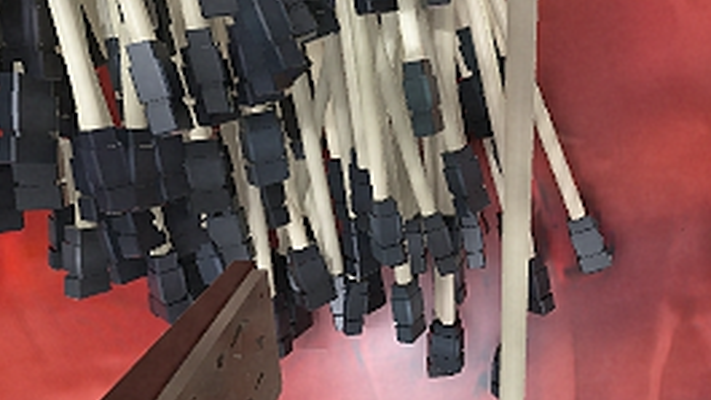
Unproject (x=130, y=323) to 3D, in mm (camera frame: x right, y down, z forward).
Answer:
(-82, 48, 257)

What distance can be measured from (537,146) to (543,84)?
0.070 ft

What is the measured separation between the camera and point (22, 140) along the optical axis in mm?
158

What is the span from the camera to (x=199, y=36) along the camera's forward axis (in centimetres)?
15.9

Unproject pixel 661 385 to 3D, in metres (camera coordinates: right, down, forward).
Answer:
(0.126, 0.076, 0.226)

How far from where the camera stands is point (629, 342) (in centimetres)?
22.2

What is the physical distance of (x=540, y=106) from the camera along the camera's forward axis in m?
0.187

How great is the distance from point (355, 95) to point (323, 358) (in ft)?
0.382

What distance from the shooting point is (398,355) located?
24.2cm

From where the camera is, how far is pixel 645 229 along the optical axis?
0.205 m

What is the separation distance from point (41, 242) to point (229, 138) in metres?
0.099

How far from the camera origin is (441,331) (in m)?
0.219

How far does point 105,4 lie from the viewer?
6.50 inches

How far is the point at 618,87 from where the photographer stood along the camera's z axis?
19.0 centimetres

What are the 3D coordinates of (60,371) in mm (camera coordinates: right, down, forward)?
(-112, 69, 271)
